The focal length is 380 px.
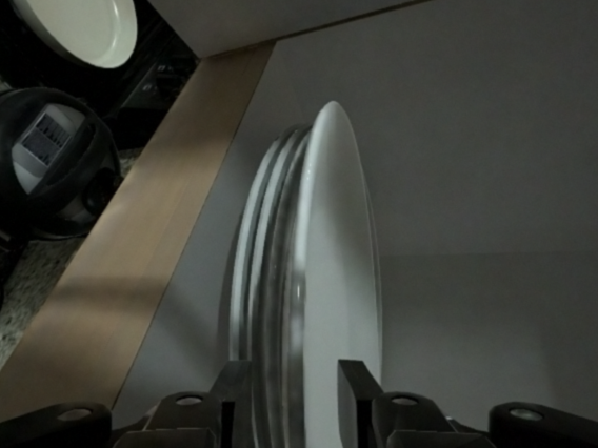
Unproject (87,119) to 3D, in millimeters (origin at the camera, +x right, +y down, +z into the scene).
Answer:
(-340, -168, 608)

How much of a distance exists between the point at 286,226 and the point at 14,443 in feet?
0.41

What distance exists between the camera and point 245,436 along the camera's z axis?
0.10 m

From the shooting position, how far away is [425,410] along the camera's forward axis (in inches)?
2.59

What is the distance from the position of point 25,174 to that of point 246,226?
49.9 cm

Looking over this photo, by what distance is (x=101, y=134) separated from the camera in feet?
1.90

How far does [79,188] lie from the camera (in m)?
0.54

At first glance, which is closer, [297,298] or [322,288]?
[297,298]

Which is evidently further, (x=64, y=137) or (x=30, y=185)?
(x=64, y=137)

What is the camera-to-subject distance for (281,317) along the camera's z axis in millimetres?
160

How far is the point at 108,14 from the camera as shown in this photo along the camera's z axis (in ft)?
2.85

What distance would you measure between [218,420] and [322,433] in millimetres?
154

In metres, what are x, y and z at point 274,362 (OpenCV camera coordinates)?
(-0.010, 0.053, 0.146)

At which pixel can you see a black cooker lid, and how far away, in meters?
[27,162], 0.516 meters

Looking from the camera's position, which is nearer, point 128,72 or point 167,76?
point 167,76

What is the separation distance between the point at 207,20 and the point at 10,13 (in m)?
0.66

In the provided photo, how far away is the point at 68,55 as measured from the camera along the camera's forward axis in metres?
0.72

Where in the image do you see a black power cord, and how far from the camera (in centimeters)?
[10,256], 68.8 centimeters

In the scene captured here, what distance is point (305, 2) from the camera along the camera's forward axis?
0.25 m
